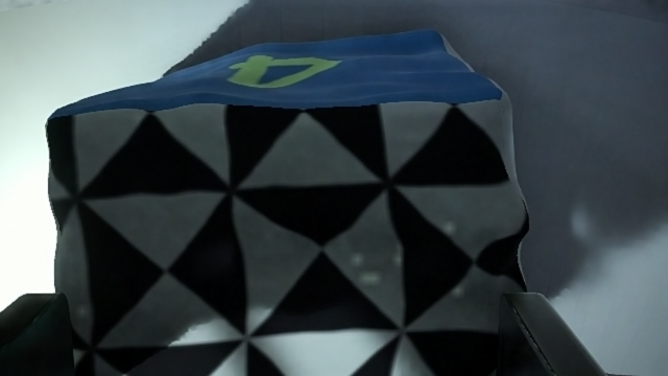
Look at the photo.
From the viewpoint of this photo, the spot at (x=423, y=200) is 12.9 cm away.
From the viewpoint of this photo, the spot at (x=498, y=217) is 12.9 cm away.
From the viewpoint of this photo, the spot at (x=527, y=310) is 11.5 cm away.
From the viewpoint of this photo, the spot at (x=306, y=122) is 12.7 cm away.
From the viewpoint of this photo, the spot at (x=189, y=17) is 20.3 cm away.
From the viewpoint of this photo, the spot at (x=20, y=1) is 20.3 cm away.
